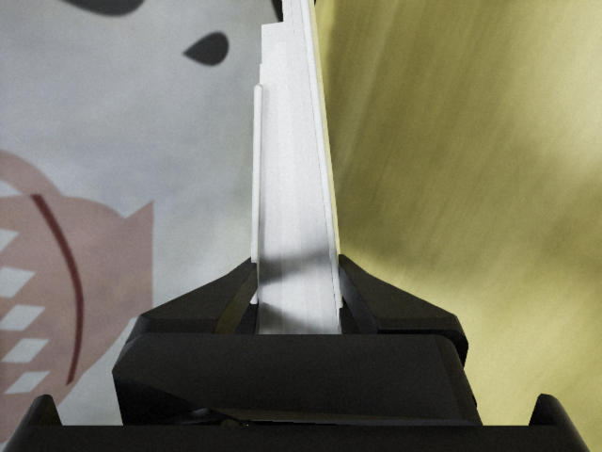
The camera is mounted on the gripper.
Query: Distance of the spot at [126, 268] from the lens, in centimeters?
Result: 35.5 centimeters.
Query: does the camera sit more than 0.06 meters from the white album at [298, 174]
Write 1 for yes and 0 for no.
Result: 1
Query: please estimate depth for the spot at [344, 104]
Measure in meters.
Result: 0.330 meters.
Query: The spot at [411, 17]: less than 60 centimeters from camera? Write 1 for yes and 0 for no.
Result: 1
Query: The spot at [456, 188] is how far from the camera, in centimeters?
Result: 27.2 centimeters.
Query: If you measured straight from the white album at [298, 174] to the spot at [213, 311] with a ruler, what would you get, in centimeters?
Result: 5.9 centimeters.
